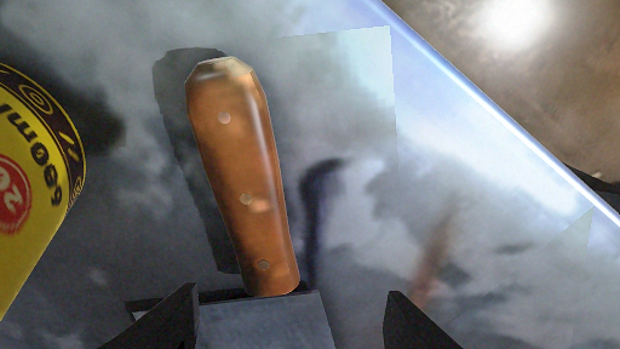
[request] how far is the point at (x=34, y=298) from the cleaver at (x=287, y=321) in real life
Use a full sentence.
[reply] The vector from the cleaver at (x=287, y=321) to the point at (x=34, y=298) has a length of 5.5 inches.
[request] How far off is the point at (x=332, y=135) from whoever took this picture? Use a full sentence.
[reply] The point at (x=332, y=135) is at a depth of 7.6 inches.
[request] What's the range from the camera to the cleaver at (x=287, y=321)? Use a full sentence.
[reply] The cleaver at (x=287, y=321) sits 9.2 inches from the camera.
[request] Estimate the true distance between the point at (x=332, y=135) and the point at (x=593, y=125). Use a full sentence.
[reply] The direct distance between the point at (x=332, y=135) and the point at (x=593, y=125) works out to 44.6 inches.
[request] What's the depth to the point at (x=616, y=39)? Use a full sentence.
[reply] The camera sees the point at (x=616, y=39) at a depth of 38.5 inches.
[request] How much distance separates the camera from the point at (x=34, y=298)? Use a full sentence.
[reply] The scene depth at the point at (x=34, y=298) is 9.2 inches.
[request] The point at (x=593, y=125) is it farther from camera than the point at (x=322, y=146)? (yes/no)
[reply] Yes
